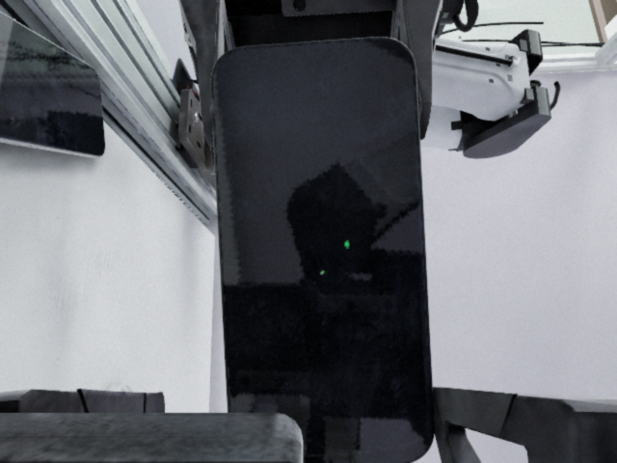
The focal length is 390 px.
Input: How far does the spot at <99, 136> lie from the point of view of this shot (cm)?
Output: 31.4 centimeters
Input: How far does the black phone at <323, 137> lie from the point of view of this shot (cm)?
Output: 13.2 centimeters
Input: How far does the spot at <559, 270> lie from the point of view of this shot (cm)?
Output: 67.8 centimeters
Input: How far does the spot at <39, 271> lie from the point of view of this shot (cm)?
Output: 25.1 centimeters
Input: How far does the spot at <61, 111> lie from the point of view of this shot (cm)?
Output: 26.5 centimeters
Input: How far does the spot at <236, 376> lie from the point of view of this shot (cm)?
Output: 13.4 centimeters
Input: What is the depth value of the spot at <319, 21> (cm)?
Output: 18.7 centimeters
